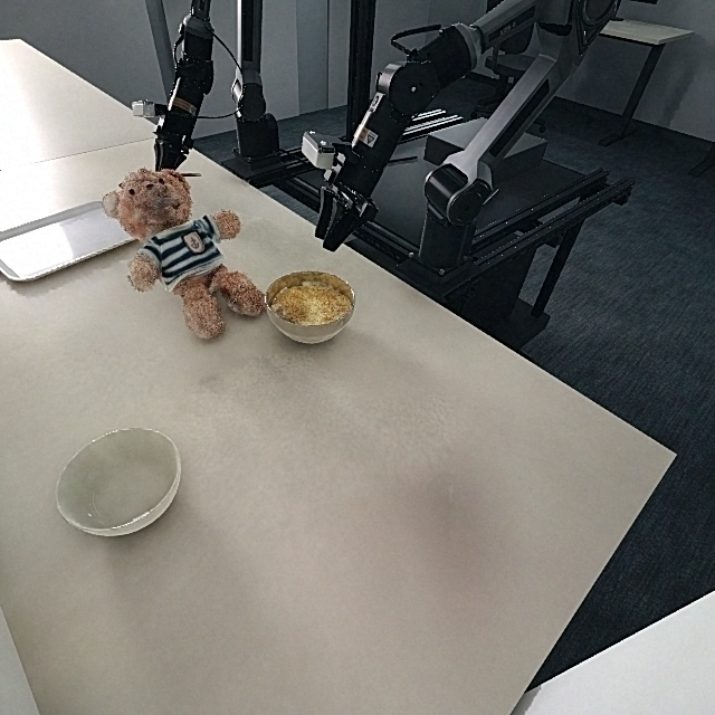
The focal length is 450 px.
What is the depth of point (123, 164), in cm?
113.3
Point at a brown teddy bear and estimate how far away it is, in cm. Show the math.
Location: (152, 203)
Endpoints: (156, 172), (215, 337)
Size in the image = sqrt((215 - 156)^2 + (337 - 172)^2) = 175 px
Physical size ≈ 27.7 cm
Distance = focal length * physical size / size in the image = 450 * 27.7 / 175 = 71.2 cm
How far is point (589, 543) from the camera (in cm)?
50.8
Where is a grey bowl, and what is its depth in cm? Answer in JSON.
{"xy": [310, 334], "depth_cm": 65.2}
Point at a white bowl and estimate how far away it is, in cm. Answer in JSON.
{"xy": [118, 465], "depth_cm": 52.3}
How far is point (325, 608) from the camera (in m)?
0.446
